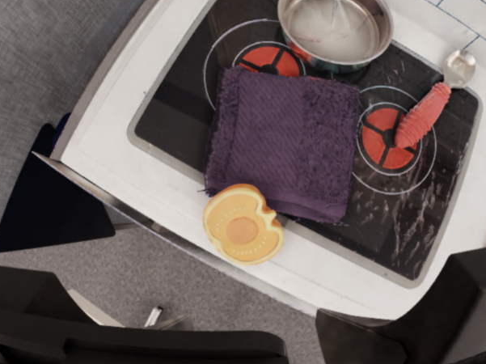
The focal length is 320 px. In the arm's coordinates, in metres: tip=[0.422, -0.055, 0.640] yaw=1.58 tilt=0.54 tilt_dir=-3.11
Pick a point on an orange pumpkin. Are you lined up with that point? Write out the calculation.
Orange pumpkin: at (251, 223)
Going straight down, the gripper lands at: (255, 230)
Error right in the picture ≈ -0.001 m
Error up in the picture ≈ 0.047 m
Picture right, in the arm's axes = (cos(yaw), sin(yaw)) = (cos(1.58), sin(1.58)) = (-0.009, 1.000)
Picture up, in the arm's axes = (-sin(yaw), cos(yaw)) = (-1.000, -0.009)
Move = error right × picture right + error up × picture up = -0.001 × (-0.009, 1.000) + 0.047 × (-1.000, -0.009) = (-0.047, -0.001) m
Goal = tip + move = (0.422, -0.055) + (-0.047, -0.001) = (0.375, -0.056) m
Length of the move = √((-0.047)² + (-0.001)²) = 0.047 m
Lined up (within 0.02 m)? 0.047 ≥ 0.02, so no
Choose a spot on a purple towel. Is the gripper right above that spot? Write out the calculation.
Purple towel: at (297, 145)
Going straight down, the gripper lands at: (255, 230)
Error right in the picture ≈ 0.037 m
Error up in the picture ≈ 0.102 m
Picture right, in the arm's axes = (cos(yaw), sin(yaw)) = (cos(1.58), sin(1.58)) = (-0.009, 1.000)
Picture up, in the arm's axes = (-sin(yaw), cos(yaw)) = (-1.000, -0.009)
Move = error right × picture right + error up × picture up = 0.037 × (-0.009, 1.000) + 0.102 × (-1.000, -0.009) = (-0.102, 0.036) m
Goal = tip + move = (0.422, -0.055) + (-0.102, 0.036) = (0.320, -0.019) m
Length of the move = √((-0.102)² + 0.036²) = 0.108 m
Lined up (within 0.02 m)? 0.108 ≥ 0.02, so no
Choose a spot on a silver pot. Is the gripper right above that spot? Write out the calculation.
Silver pot: at (342, 6)
Going straight down, the gripper lands at: (255, 230)
Error right in the picture ≈ 0.093 m
Error up in the picture ≈ 0.235 m
Picture right, in the arm's axes = (cos(yaw), sin(yaw)) = (cos(1.58), sin(1.58)) = (-0.009, 1.000)
Picture up, in the arm's axes = (-sin(yaw), cos(yaw)) = (-1.000, -0.009)
Move = error right × picture right + error up × picture up = 0.093 × (-0.009, 1.000) + 0.235 × (-1.000, -0.009) = (-0.236, 0.091) m
Goal = tip + move = (0.422, -0.055) + (-0.236, 0.091) = (0.186, 0.036) m
Length of the move = √((-0.236)² + 0.091²) = 0.253 m
Lined up (within 0.02 m)? 0.253 ≥ 0.02, so no
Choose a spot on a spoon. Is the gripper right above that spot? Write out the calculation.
Spoon: at (456, 70)
Going straight down, the gripper lands at: (255, 230)
Error right in the picture ≈ 0.202 m
Error up in the picture ≈ 0.172 m
Picture right, in the arm's axes = (cos(yaw), sin(yaw)) = (cos(1.58), sin(1.58)) = (-0.009, 1.000)
Picture up, in the arm's axes = (-sin(yaw), cos(yaw)) = (-1.000, -0.009)
Move = error right × picture right + error up × picture up = 0.202 × (-0.009, 1.000) + 0.172 × (-1.000, -0.009) = (-0.174, 0.200) m
Goal = tip + move = (0.422, -0.055) + (-0.174, 0.200) = (0.248, 0.145) m
Length of the move = √((-0.174)² + 0.200²) = 0.265 m
Lined up (within 0.02 m)? 0.265 ≥ 0.02, so no
